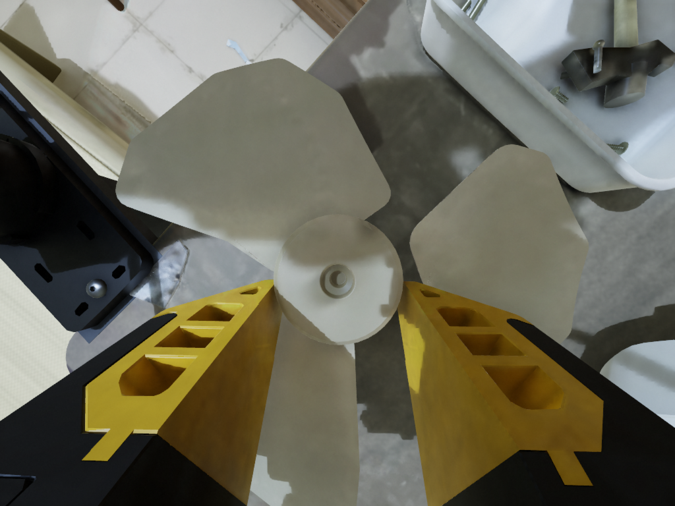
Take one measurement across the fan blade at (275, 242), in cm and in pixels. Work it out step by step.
Physical size ≈ 13.6 cm
Edge pixels: (203, 82), (357, 422)
Apparent size = √((357 - 203)² + (422 - 82)²) = 373 px
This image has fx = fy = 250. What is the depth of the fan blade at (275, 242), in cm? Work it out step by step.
Distance = focal length · physical size / apparent size = 250 · 13.6 / 373 = 9.1 cm
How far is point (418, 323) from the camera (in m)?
0.074
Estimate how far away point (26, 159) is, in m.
0.154
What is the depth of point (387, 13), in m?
0.165
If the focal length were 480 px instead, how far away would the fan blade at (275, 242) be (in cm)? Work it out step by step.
Distance = focal length · physical size / apparent size = 480 · 13.6 / 373 = 17.5 cm
